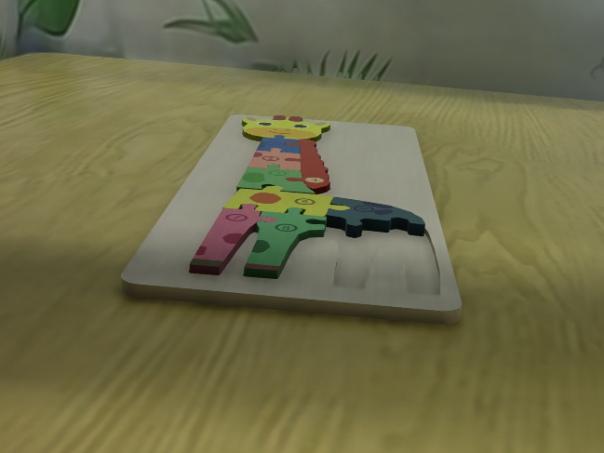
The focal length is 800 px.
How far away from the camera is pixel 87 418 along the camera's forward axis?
0.757ft

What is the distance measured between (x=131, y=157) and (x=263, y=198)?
0.130 m

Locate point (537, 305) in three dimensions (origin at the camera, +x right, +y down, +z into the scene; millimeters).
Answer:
(95, 32, 322)

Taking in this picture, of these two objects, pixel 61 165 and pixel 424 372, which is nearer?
pixel 424 372

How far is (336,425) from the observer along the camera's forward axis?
234mm

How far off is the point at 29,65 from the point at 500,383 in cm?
66.4

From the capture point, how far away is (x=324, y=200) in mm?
407

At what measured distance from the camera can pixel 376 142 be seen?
54.5 cm

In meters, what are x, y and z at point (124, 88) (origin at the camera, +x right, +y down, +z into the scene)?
(-0.156, -0.121, 0.709)

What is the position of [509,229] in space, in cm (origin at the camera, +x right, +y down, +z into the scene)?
(10.6, 0.1, 40.9)

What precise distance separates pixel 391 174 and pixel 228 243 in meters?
0.159

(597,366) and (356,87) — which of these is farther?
(356,87)

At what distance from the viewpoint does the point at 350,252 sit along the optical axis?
35.8cm

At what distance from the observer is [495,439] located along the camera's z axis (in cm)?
23.2

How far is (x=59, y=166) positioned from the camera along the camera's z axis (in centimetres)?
47.2

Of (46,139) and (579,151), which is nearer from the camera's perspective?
(46,139)

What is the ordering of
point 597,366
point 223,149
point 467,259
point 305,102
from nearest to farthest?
point 597,366, point 467,259, point 223,149, point 305,102

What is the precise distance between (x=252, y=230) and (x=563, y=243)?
0.153m

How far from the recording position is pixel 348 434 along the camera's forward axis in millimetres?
230

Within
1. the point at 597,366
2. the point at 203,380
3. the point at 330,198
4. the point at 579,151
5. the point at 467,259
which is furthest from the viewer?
the point at 579,151

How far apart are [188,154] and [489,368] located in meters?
0.291

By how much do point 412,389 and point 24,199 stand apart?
0.245 meters

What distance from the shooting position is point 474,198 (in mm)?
456
